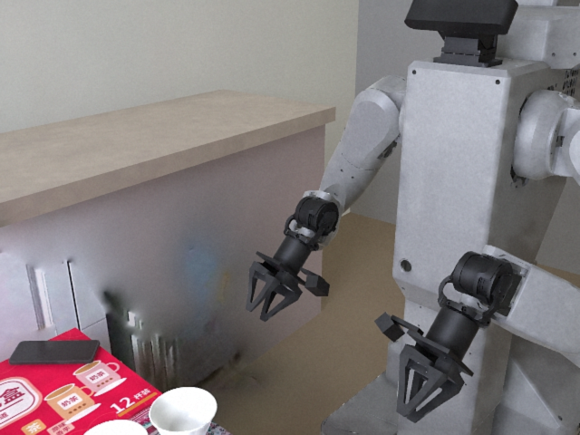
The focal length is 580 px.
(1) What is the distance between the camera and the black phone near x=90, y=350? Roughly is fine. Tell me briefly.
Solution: About 119 cm from the camera.
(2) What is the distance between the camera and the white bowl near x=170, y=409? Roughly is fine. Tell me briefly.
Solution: The white bowl near x=170, y=409 sits about 99 cm away.
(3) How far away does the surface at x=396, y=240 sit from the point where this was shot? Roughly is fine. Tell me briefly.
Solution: Depth: 112 cm.
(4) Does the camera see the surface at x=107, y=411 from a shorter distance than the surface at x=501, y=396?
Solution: yes
